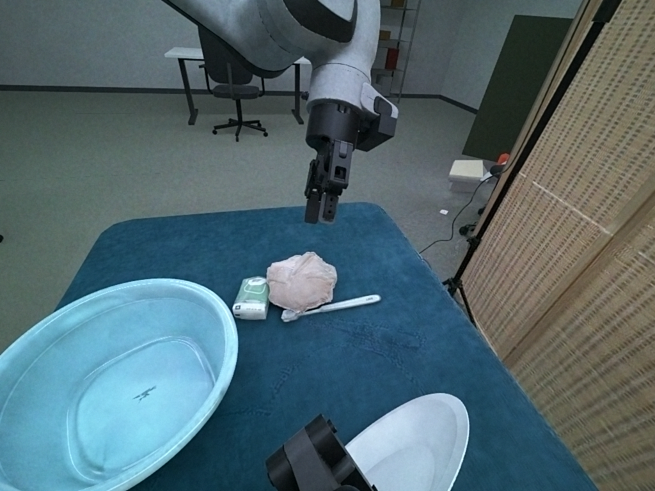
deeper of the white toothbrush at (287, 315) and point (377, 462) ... the white toothbrush at (287, 315)
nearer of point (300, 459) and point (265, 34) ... point (300, 459)
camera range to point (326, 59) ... 0.368 m
